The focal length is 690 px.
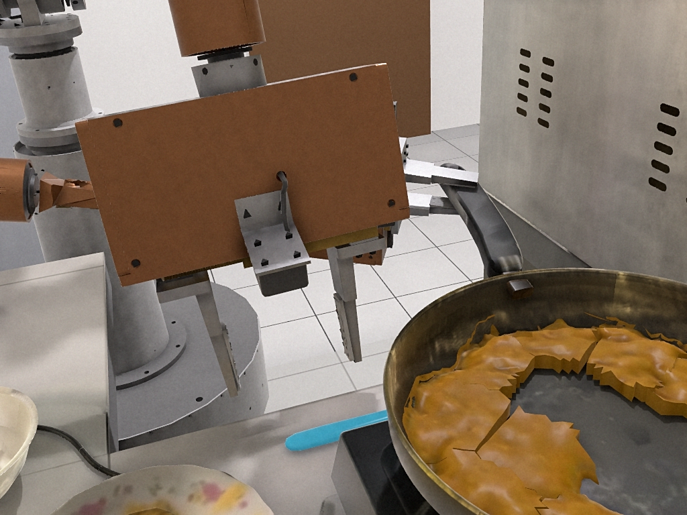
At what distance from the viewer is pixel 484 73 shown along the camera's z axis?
92.4 centimetres

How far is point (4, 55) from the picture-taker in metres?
1.957

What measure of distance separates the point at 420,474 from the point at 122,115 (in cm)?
23.1

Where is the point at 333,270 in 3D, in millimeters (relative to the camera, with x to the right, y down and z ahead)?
(-6, 8, 399)

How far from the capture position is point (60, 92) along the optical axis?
1.047 m

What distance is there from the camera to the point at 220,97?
1.104ft

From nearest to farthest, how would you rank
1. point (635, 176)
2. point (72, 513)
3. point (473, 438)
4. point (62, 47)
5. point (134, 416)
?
point (473, 438)
point (72, 513)
point (635, 176)
point (62, 47)
point (134, 416)

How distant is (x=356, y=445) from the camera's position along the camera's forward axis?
1.569ft

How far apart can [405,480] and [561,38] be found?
0.519m

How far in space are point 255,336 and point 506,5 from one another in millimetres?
768

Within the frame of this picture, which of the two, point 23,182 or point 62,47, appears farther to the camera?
point 62,47

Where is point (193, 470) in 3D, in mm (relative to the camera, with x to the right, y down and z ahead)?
(-125, 178, 579)

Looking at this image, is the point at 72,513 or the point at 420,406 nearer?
the point at 420,406

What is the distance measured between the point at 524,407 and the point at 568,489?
0.258 ft

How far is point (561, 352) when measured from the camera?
49.0 cm

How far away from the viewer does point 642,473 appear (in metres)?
0.400

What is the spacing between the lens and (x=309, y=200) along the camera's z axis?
359mm
